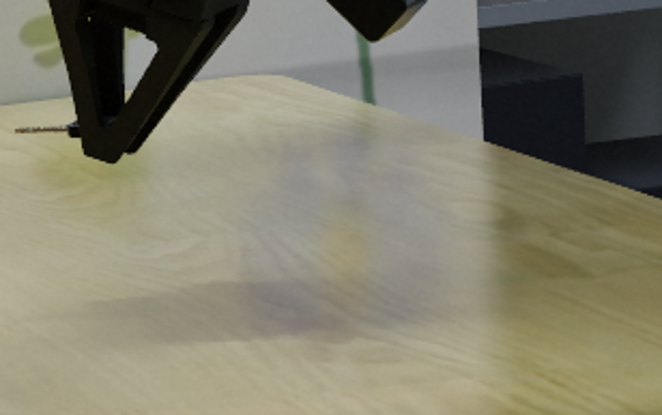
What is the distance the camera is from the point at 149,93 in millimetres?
1335

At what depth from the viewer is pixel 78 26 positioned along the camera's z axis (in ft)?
4.377

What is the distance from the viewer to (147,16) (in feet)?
4.315

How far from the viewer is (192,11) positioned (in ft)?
4.283
